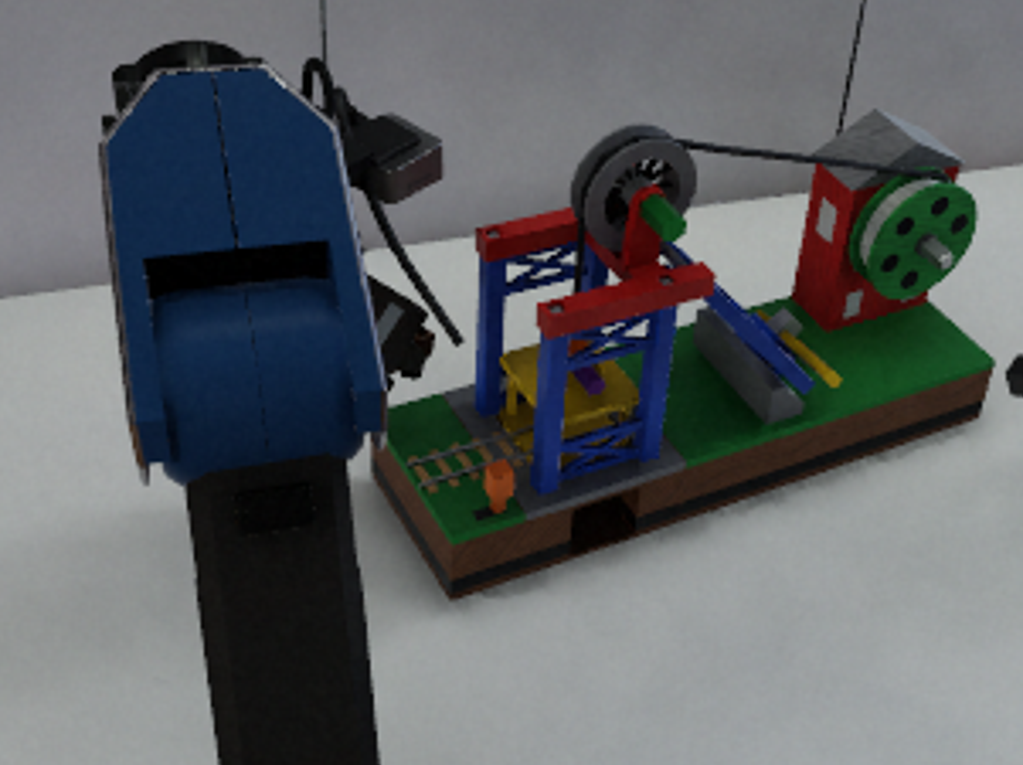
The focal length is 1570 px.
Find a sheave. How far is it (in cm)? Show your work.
Position in the image: (681, 198)
Opposite edges: (584, 221), (692, 158)
Apparent size = sqrt((692 - 584)^2 + (221 - 158)^2) = 125 px
Actual size: about 6.7 cm
Depth = focal length * actual size / apparent size = 1570 * 6.7 / 125 = 84.2 cm
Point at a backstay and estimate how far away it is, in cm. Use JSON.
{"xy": [776, 348], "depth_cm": 92.2}
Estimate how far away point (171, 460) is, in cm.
49.0
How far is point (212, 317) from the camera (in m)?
0.491
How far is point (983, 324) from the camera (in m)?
1.152
